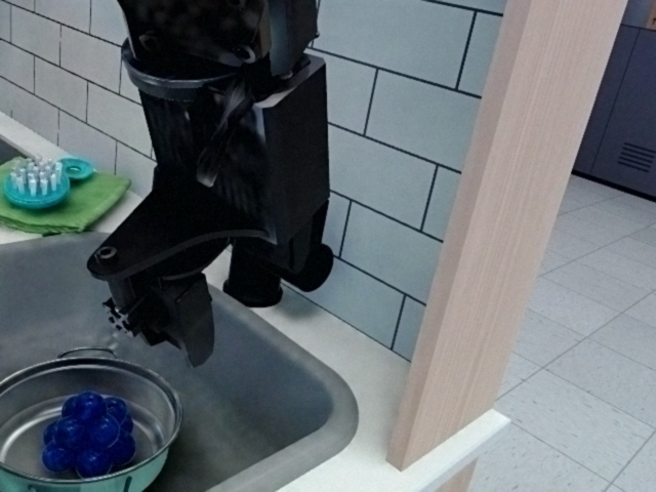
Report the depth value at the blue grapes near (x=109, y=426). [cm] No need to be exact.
33cm
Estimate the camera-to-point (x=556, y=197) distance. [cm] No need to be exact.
29cm
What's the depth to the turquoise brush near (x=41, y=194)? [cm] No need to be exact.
44cm
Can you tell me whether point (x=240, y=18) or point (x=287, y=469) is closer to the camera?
point (x=240, y=18)
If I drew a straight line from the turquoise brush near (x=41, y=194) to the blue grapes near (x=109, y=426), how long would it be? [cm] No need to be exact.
19cm
